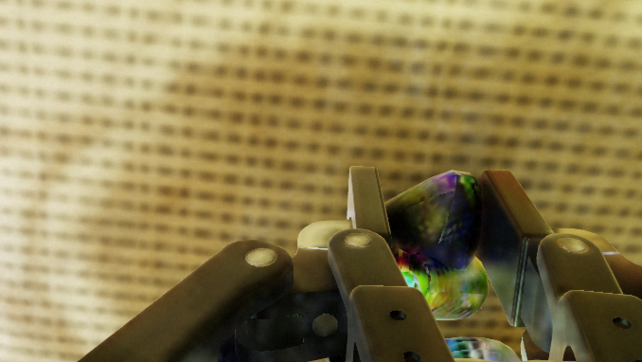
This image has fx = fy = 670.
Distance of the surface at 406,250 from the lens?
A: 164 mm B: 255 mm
A
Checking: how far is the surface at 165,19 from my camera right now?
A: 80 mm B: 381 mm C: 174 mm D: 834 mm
C
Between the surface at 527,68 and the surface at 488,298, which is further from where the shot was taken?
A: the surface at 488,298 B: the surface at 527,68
A
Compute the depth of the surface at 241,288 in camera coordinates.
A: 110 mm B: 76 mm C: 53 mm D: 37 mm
A
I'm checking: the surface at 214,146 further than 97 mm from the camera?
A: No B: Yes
B
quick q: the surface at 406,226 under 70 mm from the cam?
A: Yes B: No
B
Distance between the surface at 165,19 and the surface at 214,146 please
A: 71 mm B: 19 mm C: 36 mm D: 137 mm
C
